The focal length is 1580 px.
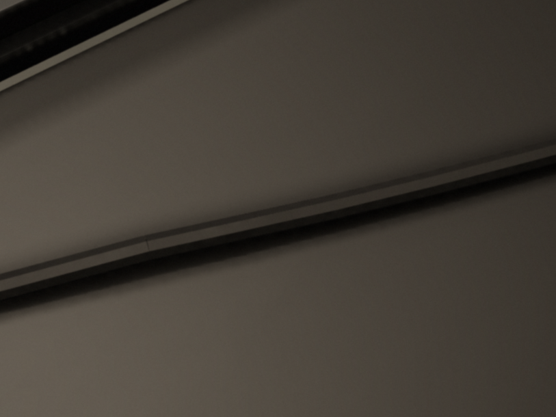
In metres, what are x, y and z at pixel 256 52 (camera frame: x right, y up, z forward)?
(-0.006, 0.040, 0.406)

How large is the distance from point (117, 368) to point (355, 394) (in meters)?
0.055

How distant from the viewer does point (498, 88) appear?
0.408 meters

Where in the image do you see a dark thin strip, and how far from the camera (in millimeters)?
(384, 197), 382 millimeters

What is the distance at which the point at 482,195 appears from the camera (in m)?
0.393

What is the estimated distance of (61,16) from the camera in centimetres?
40.0

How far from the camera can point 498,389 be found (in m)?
0.369

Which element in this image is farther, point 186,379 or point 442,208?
point 442,208

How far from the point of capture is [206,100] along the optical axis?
39.8cm

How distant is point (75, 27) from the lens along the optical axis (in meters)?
0.400

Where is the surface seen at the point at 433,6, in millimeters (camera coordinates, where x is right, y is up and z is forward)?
(41, 54, 418)

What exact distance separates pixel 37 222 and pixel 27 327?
27mm

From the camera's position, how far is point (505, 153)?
39.2 cm

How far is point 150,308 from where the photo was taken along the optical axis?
1.215 feet

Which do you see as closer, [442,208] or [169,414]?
[169,414]

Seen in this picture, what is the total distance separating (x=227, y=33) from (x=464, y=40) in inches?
2.46

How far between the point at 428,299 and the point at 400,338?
0.012 meters

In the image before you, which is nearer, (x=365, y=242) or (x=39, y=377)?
(x=39, y=377)
